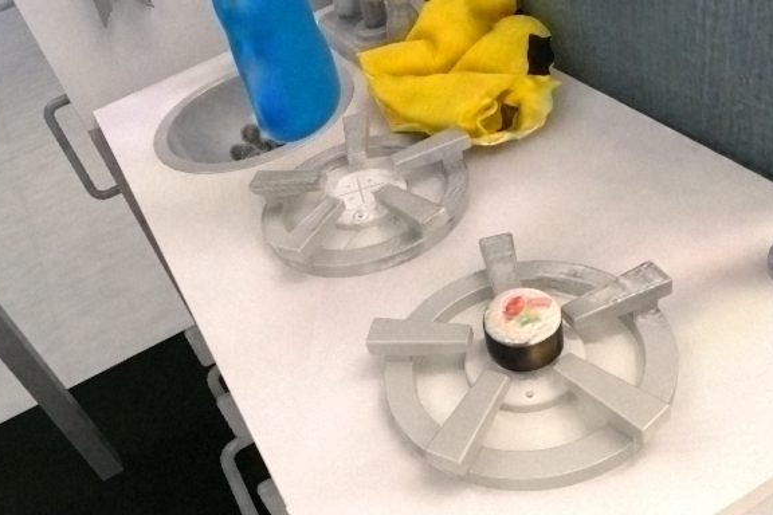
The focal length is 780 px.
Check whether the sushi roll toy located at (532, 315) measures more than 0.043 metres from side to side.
nope
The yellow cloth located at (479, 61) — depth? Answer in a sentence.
The z-distance from the camera to the yellow cloth located at (479, 61) is 0.495 metres.
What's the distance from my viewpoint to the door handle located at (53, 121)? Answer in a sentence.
Looking through the camera, the door handle located at (53, 121) is about 0.712 metres away.
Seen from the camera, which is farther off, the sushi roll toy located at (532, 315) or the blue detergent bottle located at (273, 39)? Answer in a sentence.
Of the sushi roll toy located at (532, 315) and the blue detergent bottle located at (273, 39), the more remote from the camera is the blue detergent bottle.
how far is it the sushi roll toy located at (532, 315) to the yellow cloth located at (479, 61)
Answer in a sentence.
Taking depth into account, the sushi roll toy located at (532, 315) and the yellow cloth located at (479, 61) are 0.235 metres apart.
